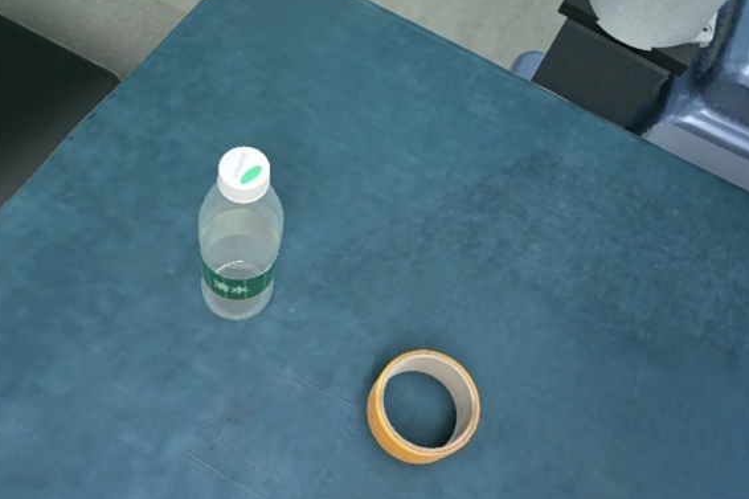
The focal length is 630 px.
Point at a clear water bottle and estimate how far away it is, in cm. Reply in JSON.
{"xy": [230, 226], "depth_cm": 43.3}
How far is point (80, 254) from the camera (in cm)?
60.2
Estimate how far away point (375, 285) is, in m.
0.619
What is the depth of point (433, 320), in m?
0.609
